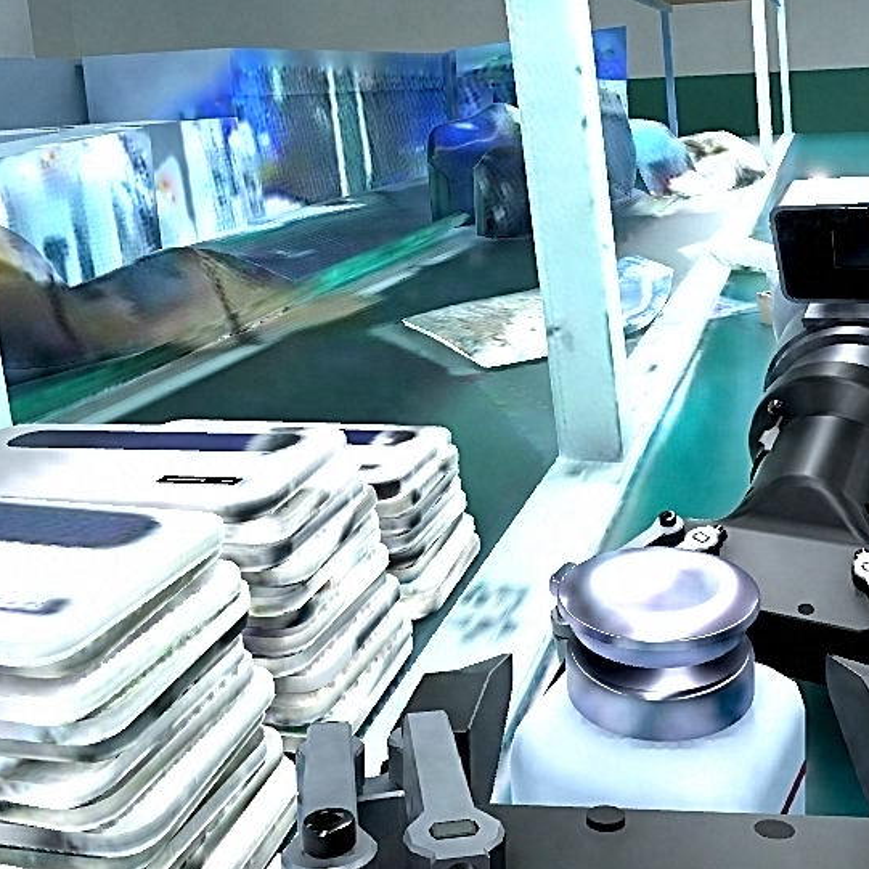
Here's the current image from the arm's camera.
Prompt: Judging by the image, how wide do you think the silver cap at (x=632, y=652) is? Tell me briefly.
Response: Looks like 3.9 cm.

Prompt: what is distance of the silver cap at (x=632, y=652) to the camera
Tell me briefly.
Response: Close to 20.8 cm.

